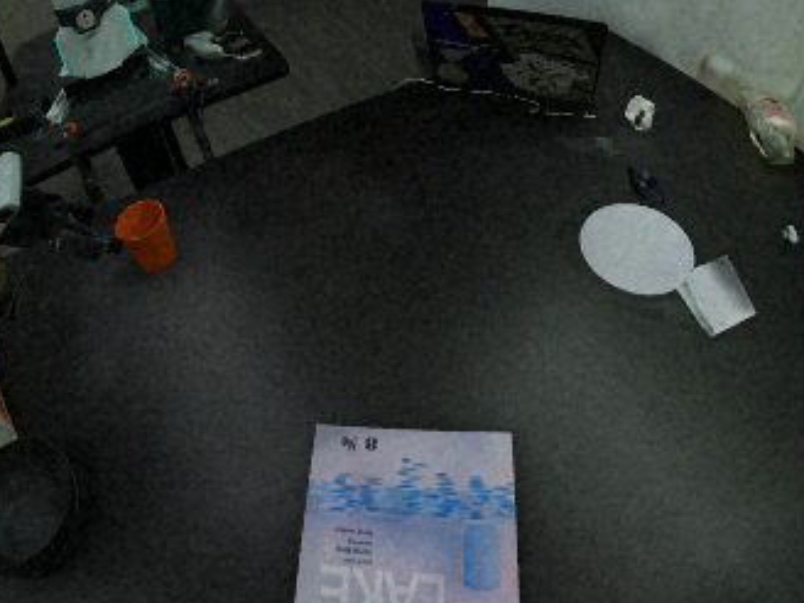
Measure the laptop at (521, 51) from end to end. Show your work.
True span ≈ 30.5 cm
Edges: (426, 37), (600, 63)
Span in pixels = √((600 - 426)² + (63 - 37)²) = 176 px
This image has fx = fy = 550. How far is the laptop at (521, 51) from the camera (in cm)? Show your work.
Distance from the camera = focal length × true span / span in pixels = 550 × 30.5 / 176 = 95.3 cm
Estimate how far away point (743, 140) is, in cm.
92.3
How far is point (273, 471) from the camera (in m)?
0.534
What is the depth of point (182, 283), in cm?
71.0
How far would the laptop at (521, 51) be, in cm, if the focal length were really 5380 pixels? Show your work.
Distance from the camera = focal length × true span / span in pixels = 5380 × 30.5 / 176 = 932.3 cm
